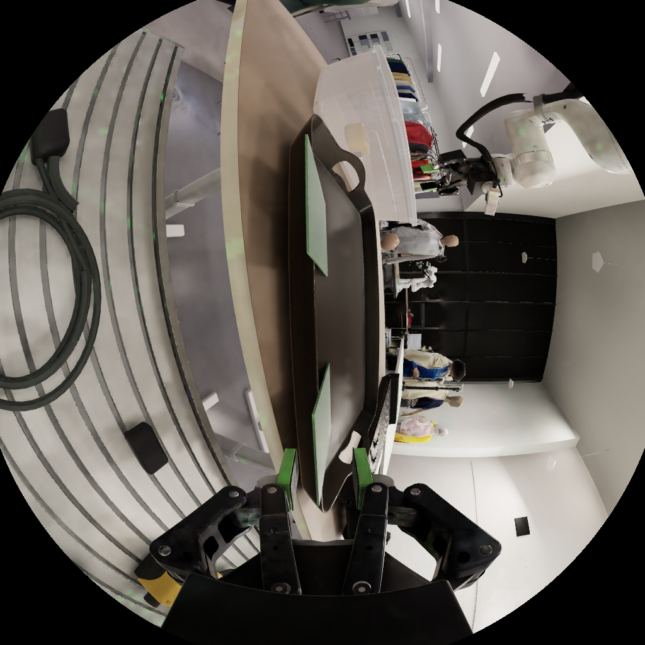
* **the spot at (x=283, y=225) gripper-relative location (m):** left: 0.03, up: 0.17, forward: 0.05
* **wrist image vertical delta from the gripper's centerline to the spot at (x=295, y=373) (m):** up: 0.05
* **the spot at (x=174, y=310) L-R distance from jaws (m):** left: 0.16
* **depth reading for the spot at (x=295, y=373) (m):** 0.18
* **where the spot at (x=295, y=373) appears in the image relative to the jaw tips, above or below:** above
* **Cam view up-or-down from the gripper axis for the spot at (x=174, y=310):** up
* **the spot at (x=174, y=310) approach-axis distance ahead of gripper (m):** 0.08
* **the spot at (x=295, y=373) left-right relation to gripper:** left
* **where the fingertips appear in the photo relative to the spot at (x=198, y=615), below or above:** above
